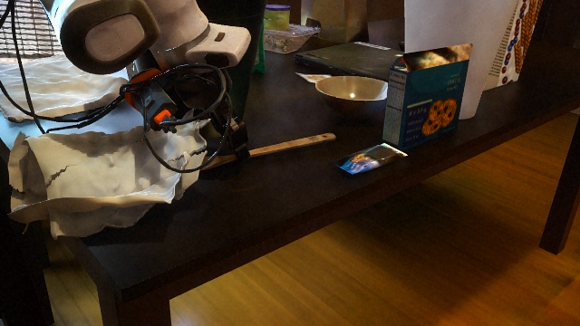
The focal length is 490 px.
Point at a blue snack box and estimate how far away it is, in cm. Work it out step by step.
Pixel: (440, 71)
Endpoints: (421, 142), (432, 49)
Size in pixels = √((432 - 421)² + (142 - 49)²) = 94 px
Actual size ≈ 17.0 cm
Depth = focal length × actual size / size in pixels = 490 × 17.0 / 94 = 88.6 cm
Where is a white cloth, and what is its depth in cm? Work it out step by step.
Pixel: (64, 173)
Endpoints: (13, 186), (198, 178)
Size in pixels = √((198 - 13)² + (186 - 178)²) = 185 px
Actual size ≈ 24.8 cm
Depth = focal length × actual size / size in pixels = 490 × 24.8 / 185 = 65.7 cm
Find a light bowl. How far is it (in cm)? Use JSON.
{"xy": [343, 90], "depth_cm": 106.6}
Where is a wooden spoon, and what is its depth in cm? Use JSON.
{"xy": [320, 139], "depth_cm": 86.3}
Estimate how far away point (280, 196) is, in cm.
70.9
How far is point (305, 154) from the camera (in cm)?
84.3
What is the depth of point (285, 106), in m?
1.061
